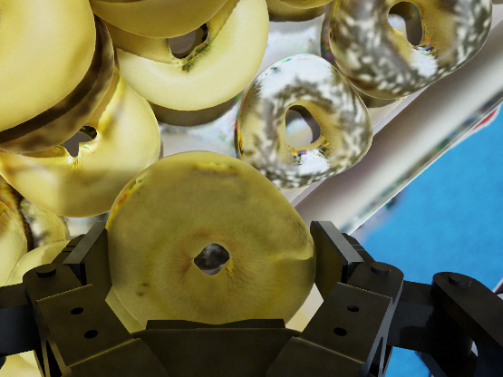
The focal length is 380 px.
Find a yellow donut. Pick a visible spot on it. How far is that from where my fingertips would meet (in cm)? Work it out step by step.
Where the fingertips would meet: pixel (214, 241), depth ~ 15.2 cm
Yellow donut: pixel (158, 262), depth ~ 13.3 cm
Forward = object depth - fingertip depth = 13.3 - 15.2 = -1.9 cm
Right of the fingertips ~ -1.9 cm
Down from the fingertips ~ 0.4 cm
Distance = sqrt(forward**2 + right**2 + down**2) = sqrt((-1.9)**2 + (-1.9)**2 + 0.4**2) = 2.7 cm
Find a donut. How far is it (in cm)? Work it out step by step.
Location: (312, 159)
Edges: (257, 76), (338, 173)
Size in the image = sqrt((338 - 257)**2 + (173 - 76)**2) = 126 px
Physical size ~ 6.5 cm
Distance from the camera = focal length * physical size / size in the image = 380 * 6.5 / 126 = 19.6 cm
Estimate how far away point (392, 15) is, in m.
0.202
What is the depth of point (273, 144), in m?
0.194
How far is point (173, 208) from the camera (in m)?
0.126
